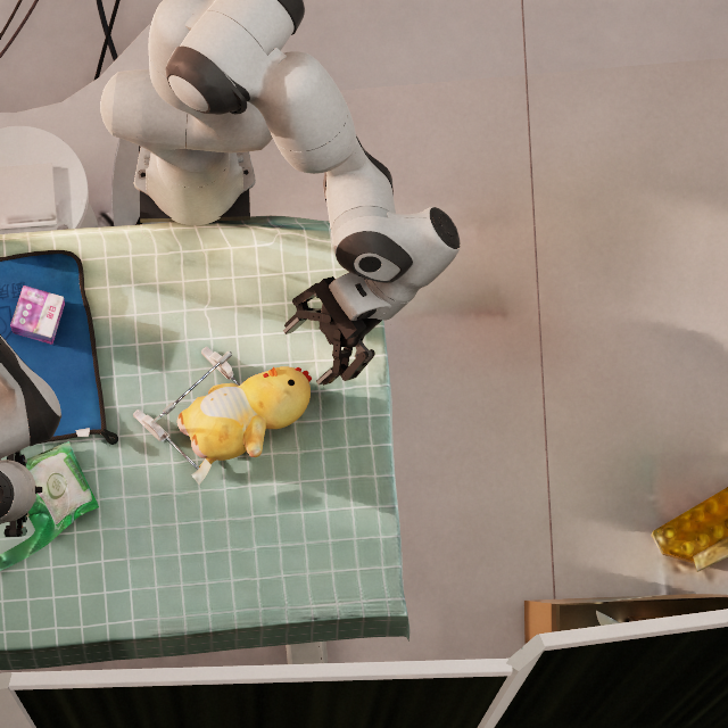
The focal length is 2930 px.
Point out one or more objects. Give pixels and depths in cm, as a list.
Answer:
- amber egg tray (700, 534): 517.9 cm
- yellow plush toy (216, 421): 437.0 cm

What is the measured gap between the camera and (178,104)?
4095mm

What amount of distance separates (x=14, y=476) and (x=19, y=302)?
513 mm

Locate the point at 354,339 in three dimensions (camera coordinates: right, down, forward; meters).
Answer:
(-0.014, -0.036, 4.292)

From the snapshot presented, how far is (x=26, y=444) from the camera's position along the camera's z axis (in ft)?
13.303

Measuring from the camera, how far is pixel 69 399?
4471 millimetres

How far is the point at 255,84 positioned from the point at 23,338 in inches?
30.98

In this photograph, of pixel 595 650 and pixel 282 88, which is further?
pixel 282 88

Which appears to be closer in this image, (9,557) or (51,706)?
(51,706)

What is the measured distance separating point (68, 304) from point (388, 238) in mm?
624

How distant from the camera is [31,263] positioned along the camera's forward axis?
4.521 m

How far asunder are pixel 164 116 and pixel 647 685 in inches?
42.05

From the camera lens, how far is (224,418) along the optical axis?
437.2 cm

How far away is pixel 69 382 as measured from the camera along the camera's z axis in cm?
447.7

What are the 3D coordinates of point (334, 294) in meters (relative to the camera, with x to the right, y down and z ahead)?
(-0.042, -0.100, 4.202)

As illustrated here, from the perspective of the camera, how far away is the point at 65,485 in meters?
4.419

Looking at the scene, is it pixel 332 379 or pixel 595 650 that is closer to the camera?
pixel 595 650

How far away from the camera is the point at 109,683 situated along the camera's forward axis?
330.0cm
